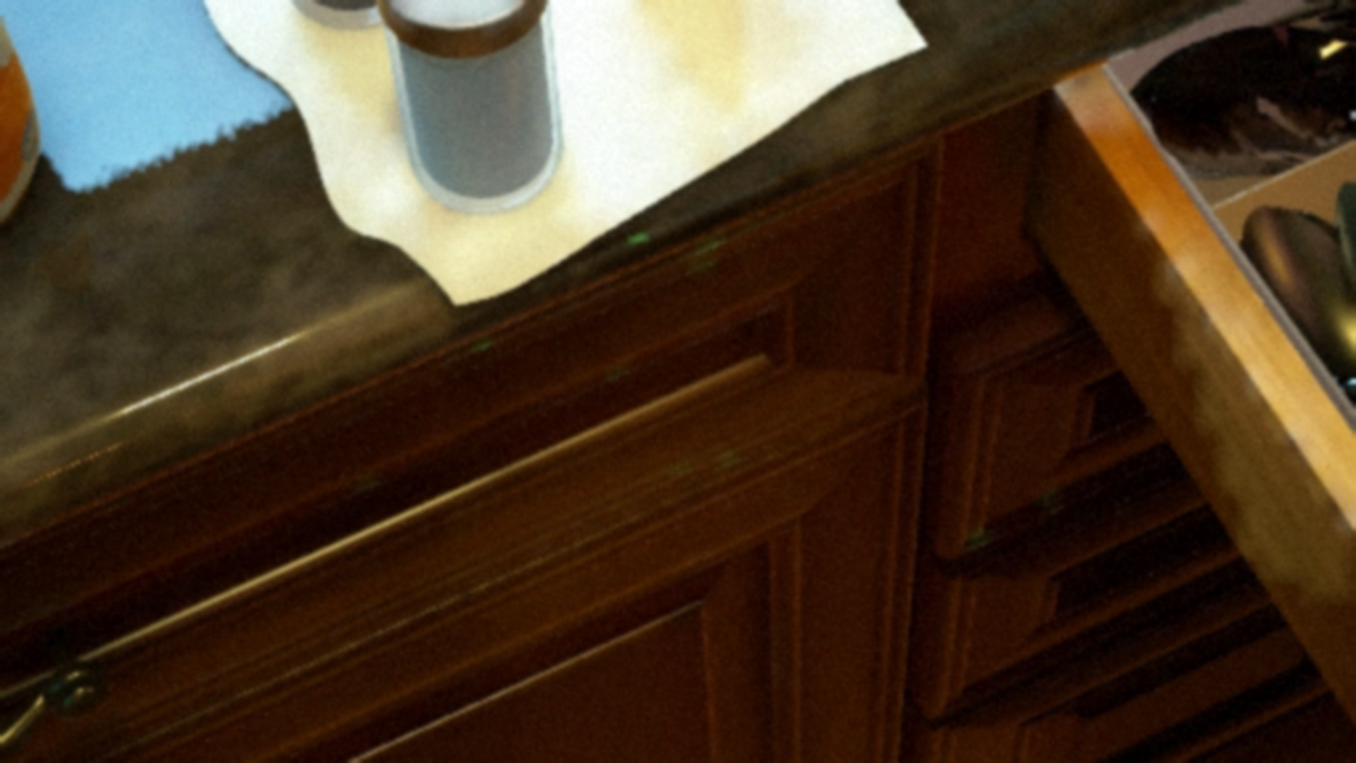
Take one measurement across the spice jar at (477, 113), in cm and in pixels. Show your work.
Actual size: about 4.1 cm
Edge pixels: (402, 123), (558, 103)
Size in pixels = sqrt((558 - 402)^2 + (123 - 103)^2) = 157 px
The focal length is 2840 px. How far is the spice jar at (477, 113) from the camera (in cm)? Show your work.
Depth = focal length * actual size / size in pixels = 2840 * 4.1 / 157 = 74.2 cm
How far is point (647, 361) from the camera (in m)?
0.869
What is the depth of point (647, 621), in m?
1.039
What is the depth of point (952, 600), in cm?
114.9
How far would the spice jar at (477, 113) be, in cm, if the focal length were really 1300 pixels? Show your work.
Depth = focal length * actual size / size in pixels = 1300 * 4.1 / 157 = 33.9 cm
